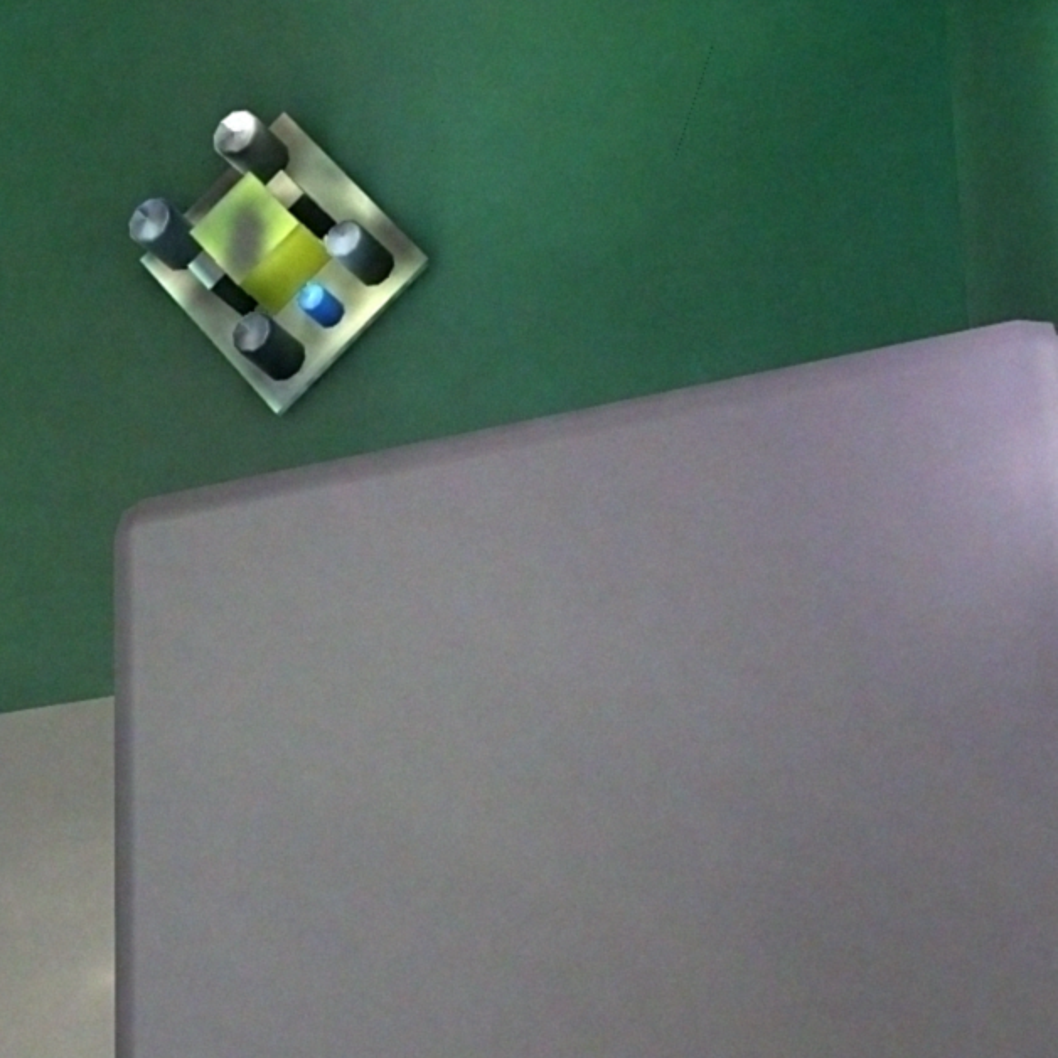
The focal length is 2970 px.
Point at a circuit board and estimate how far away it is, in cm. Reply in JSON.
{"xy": [305, 290], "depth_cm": 57.4}
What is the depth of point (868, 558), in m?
0.31
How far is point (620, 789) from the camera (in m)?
0.31
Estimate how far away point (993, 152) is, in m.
0.53
